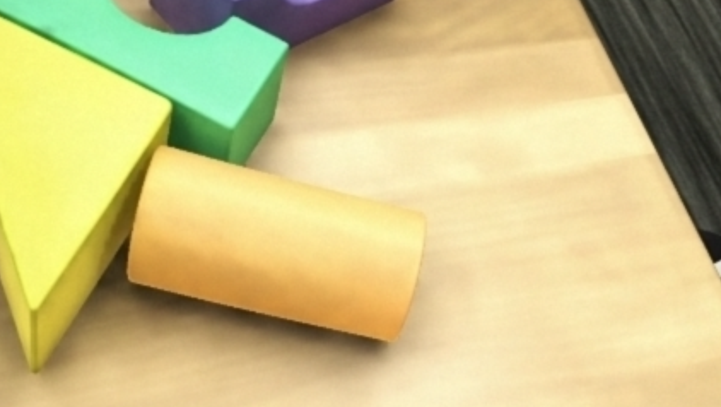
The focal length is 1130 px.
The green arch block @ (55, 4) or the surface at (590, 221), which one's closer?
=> The green arch block @ (55, 4)
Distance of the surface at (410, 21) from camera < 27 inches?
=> Yes
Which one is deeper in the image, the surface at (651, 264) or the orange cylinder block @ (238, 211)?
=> The surface at (651, 264)
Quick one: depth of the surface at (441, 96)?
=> About 15.4 inches
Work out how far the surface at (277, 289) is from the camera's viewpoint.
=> About 12.0 inches
